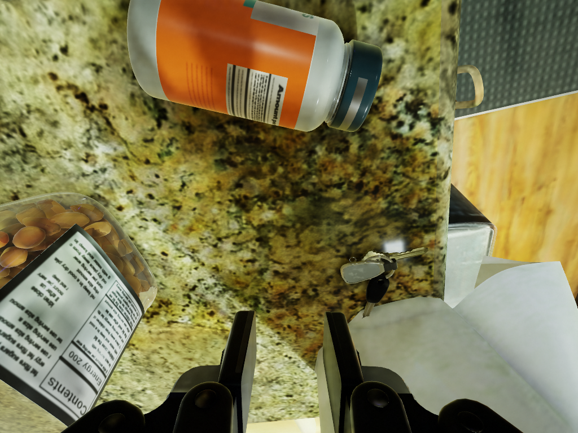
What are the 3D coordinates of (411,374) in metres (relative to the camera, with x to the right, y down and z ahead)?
(0.093, 0.121, 0.219)

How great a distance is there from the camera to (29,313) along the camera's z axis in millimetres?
142

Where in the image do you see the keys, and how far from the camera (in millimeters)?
(378, 259), 232 millimeters

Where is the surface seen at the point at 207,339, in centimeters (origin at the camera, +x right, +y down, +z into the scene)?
(-8.5, 12.8, 30.0)

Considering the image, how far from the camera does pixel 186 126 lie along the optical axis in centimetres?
18.0

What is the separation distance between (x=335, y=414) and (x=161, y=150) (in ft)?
0.576

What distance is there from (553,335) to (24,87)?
15.25 inches

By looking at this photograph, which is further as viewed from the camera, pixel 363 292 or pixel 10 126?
pixel 363 292

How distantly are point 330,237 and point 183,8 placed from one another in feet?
0.544

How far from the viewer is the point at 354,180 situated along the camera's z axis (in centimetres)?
19.8

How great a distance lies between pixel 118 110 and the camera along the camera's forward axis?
0.176 meters

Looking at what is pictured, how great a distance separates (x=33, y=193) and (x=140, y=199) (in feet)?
0.255

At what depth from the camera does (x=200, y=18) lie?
0.112 metres

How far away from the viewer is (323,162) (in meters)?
0.192

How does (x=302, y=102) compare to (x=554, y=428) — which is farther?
(x=554, y=428)

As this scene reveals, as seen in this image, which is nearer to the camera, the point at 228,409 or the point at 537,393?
the point at 228,409

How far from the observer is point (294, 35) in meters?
0.116

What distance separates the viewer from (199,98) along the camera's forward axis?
0.426 feet
